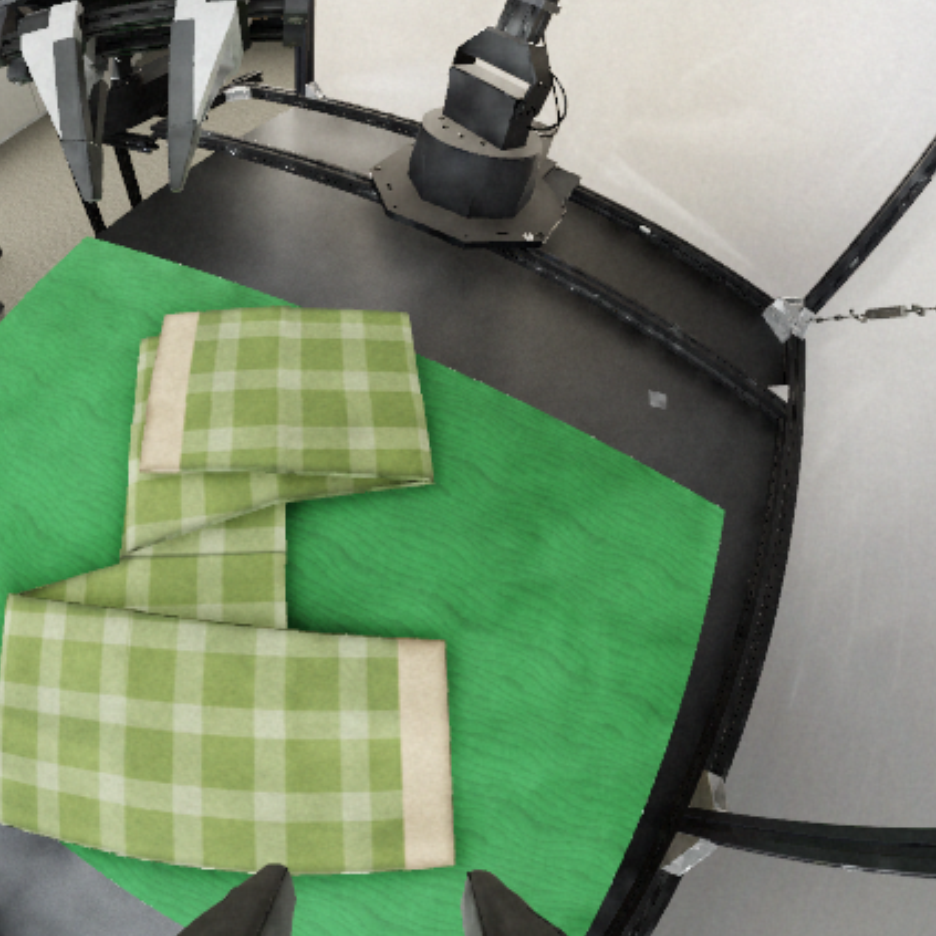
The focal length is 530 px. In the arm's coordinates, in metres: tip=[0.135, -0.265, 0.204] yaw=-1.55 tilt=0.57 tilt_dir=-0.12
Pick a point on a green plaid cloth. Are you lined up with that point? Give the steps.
Green plaid cloth: pixel (178, 740)
Spot straight below the gripper: (361, 785)
Offset right in the image ≈ -0.089 m
Offset up in the image ≈ 0.017 m
Image right, in the arm's axes = (cos(yaw), sin(yaw)) = (cos(-1.55), sin(-1.55)) = (0.021, -1.000)
Image up, in the arm's axes = (-sin(yaw), cos(yaw)) = (1.000, 0.021)
Move = offset right × image right + offset up × image up = -0.089 × (0.021, -1.000) + 0.017 × (1.000, 0.021) = (0.015, 0.089) m
Target = tip + move = (0.135, -0.265) + (0.015, 0.089) = (0.150, -0.176) m
Length of the move = √(0.015² + 0.089²) = 0.090 m
Lined up (within 0.02 m)? 0.090 ≥ 0.02, so no
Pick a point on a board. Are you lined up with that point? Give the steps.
Board: pixel (614, 618)
Spot straight below the gripper: (361, 785)
Offset right in the image ≈ 0.140 m
Offset up in the image ≈ 0.083 m
Image right, in the arm's axes = (cos(yaw), sin(yaw)) = (cos(-1.55), sin(-1.55)) = (0.021, -1.000)
Image up, in the arm's axes = (-sin(yaw), cos(yaw)) = (1.000, 0.021)
Move = offset right × image right + offset up × image up = 0.140 × (0.021, -1.000) + 0.083 × (1.000, 0.021) = (0.086, -0.138) m
Target = tip + move = (0.135, -0.265) + (0.086, -0.138) = (0.221, -0.403) m
Length of the move = √(0.086² + (-0.138)²) = 0.163 m
Lined up (within 0.02 m)? 0.163 ≥ 0.02, so no
